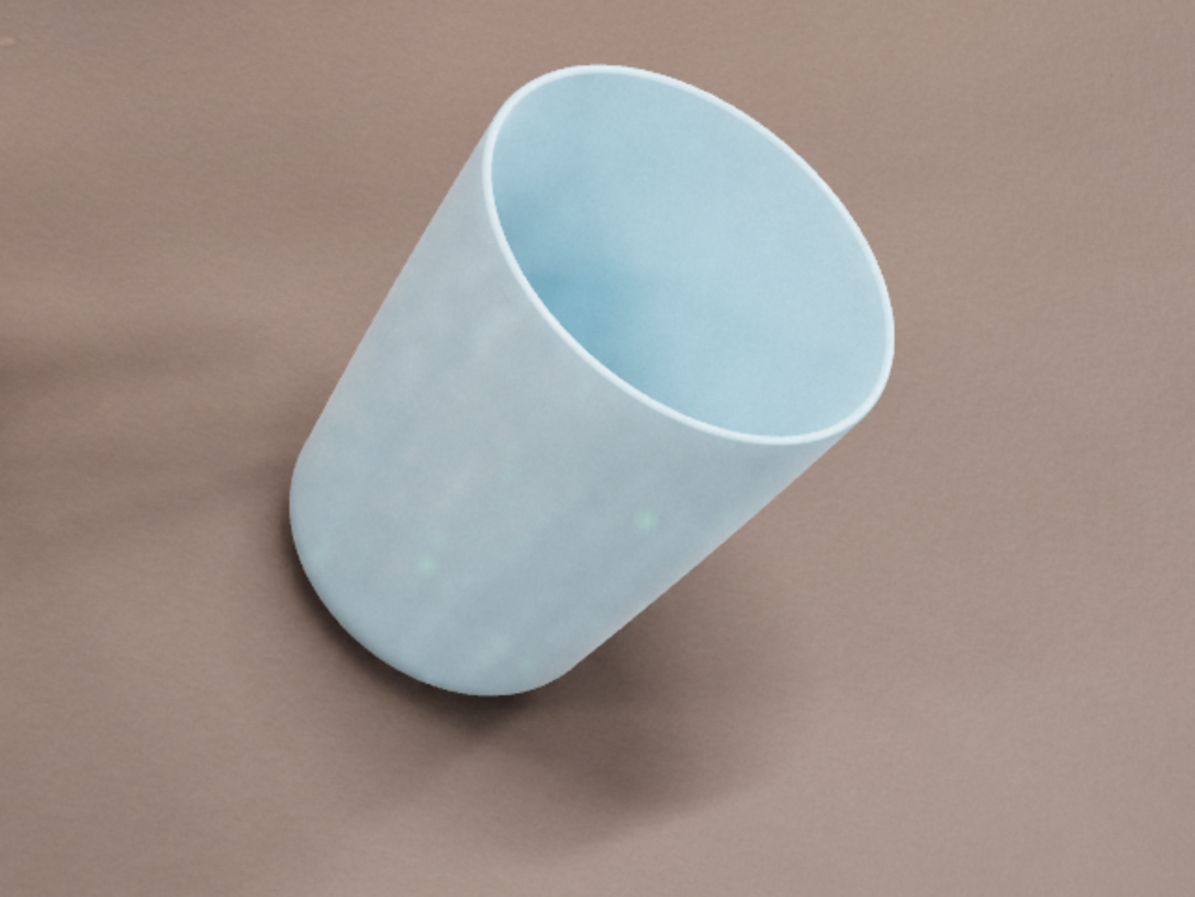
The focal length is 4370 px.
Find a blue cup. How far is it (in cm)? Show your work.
Pixel: (555, 397)
Endpoints: (331, 612), (793, 150)
Span in pixels = sqrt((793 - 331)^2 + (612 - 150)^2) = 653 px
Actual span: about 10.1 cm
Distance = focal length * actual span / span in pixels = 4370 * 10.1 / 653 = 67.6 cm
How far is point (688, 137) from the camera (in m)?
0.676
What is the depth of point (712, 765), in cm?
71.0
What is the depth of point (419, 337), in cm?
64.6
